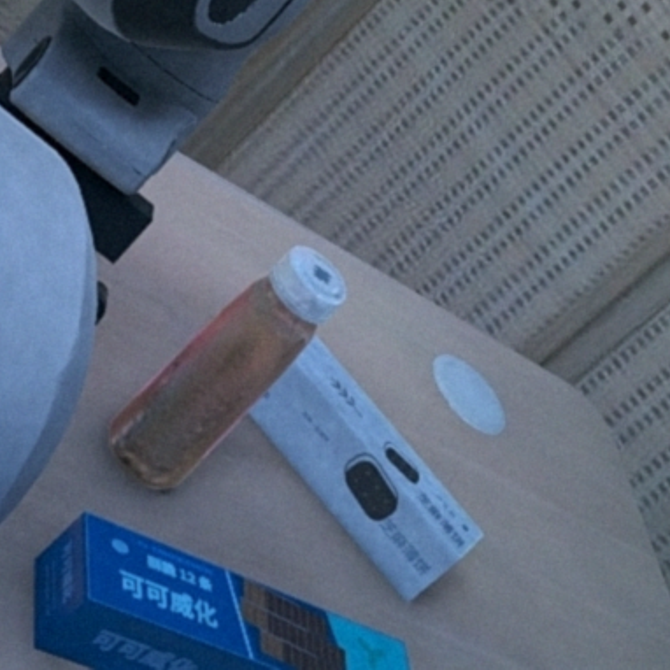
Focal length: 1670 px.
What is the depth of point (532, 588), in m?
1.16
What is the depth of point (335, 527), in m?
1.03
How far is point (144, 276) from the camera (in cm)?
106.5
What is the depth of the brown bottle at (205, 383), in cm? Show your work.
Real size ≈ 5.0 cm
Endpoints: (177, 354), (241, 419)
Apparent size = √((241 − 177)² + (419 − 354)²) = 91 px
Distance from the camera = focal length × real size ÷ apparent size = 1670 × 5.0 ÷ 91 = 91.8 cm
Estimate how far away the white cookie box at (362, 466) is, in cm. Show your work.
Real size ≈ 6.3 cm
Endpoints: (322, 501), (399, 436)
Apparent size = √((399 − 322)² + (501 − 436)²) = 101 px
Distance from the camera = focal length × real size ÷ apparent size = 1670 × 6.3 ÷ 101 = 104.2 cm
